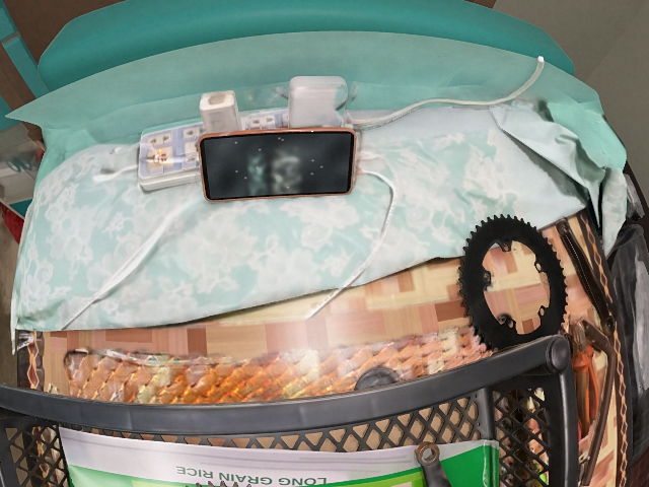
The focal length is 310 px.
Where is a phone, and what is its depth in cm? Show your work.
Location: (241, 161)
Opposite edges: (199, 167), (354, 159)
Size in the image = √((354 - 199)² + (167 - 159)²) = 155 px
Physical size ≈ 16.1 cm
Depth = focal length × physical size / size in the image = 310 × 16.1 / 155 = 32.2 cm
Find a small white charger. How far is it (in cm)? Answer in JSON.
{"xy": [213, 119], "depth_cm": 26.7}
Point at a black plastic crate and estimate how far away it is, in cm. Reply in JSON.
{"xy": [538, 361], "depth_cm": 18.1}
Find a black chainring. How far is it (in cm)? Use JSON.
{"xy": [544, 256], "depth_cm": 33.6}
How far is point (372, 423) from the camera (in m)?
0.24
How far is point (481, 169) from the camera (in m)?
0.36
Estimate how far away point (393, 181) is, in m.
0.34
